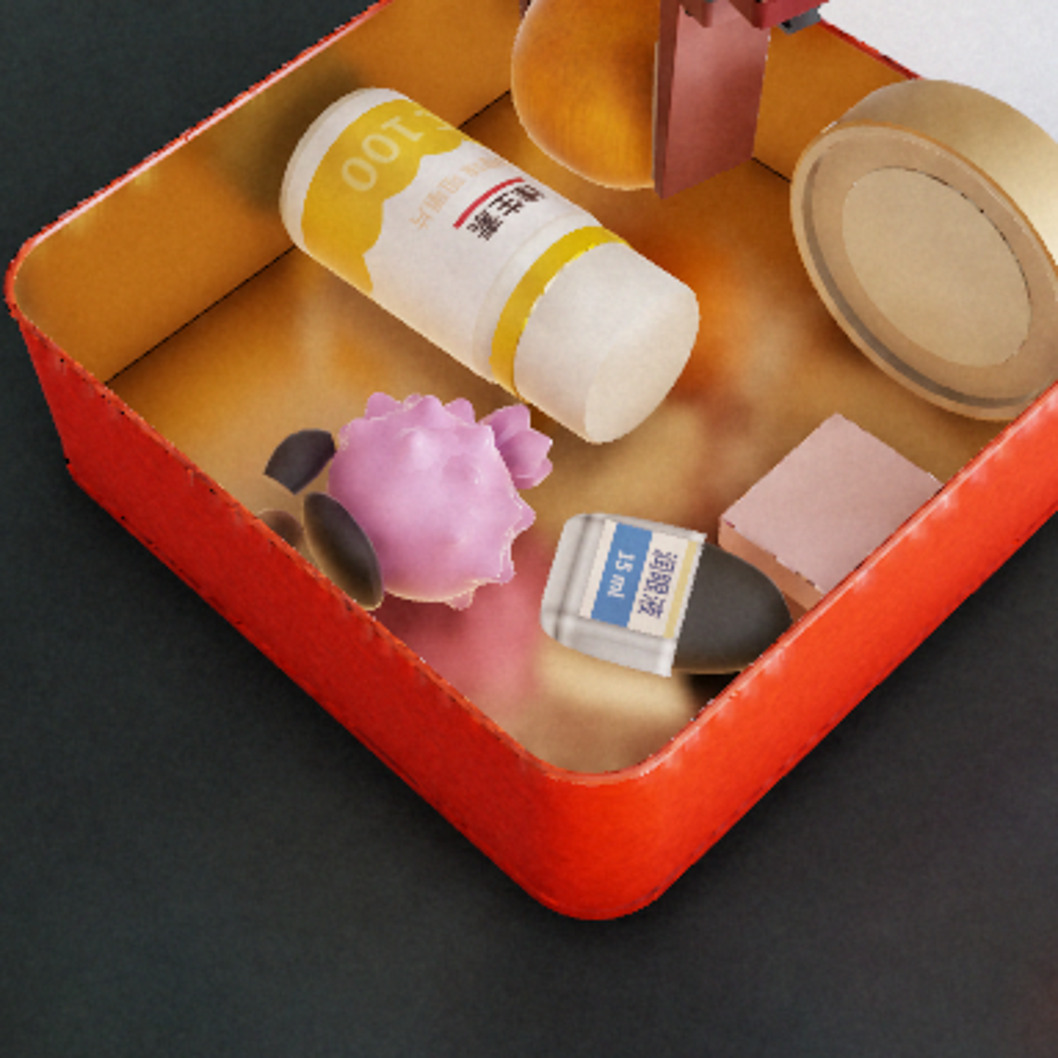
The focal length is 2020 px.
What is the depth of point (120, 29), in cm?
53.7
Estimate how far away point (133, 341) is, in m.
0.458
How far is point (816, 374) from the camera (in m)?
0.450
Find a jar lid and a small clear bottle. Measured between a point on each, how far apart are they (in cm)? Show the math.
Jar lid: at (935, 291), depth ≈ 42.1 cm
Small clear bottle: at (592, 573), depth ≈ 40.4 cm
Offset across the image ≈ 9.3 cm
Depth offset = 42.1 - 40.4 = 1.7 cm
Total distance = √(offset across the image² + depth offset²) = √(9.3² + 1.7²) = 9.5 cm
